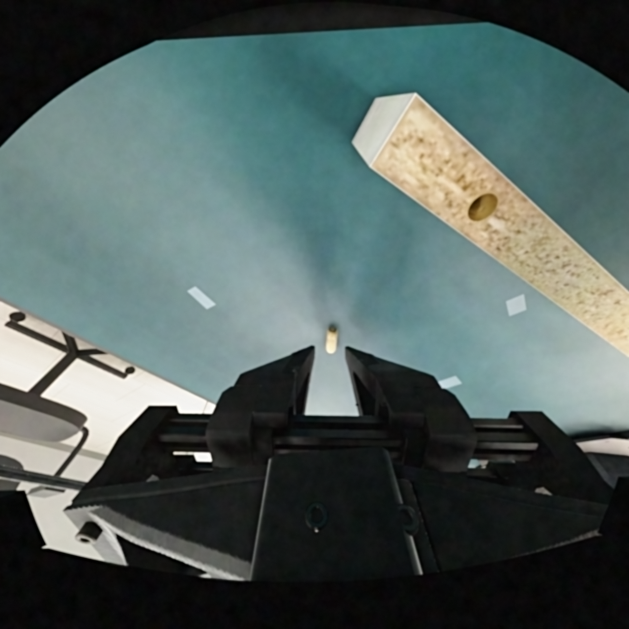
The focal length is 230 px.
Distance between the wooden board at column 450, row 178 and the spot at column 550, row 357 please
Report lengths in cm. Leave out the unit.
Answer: 22.5
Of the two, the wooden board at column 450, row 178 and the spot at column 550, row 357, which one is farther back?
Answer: spot at column 550, row 357
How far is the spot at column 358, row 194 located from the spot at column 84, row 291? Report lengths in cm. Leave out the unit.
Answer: 19.8
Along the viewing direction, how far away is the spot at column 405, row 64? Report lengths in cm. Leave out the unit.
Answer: 8.5
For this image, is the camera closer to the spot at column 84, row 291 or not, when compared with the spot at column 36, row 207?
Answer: No
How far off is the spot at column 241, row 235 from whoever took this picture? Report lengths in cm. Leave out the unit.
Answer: 13.2
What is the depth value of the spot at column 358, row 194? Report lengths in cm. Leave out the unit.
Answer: 11.5
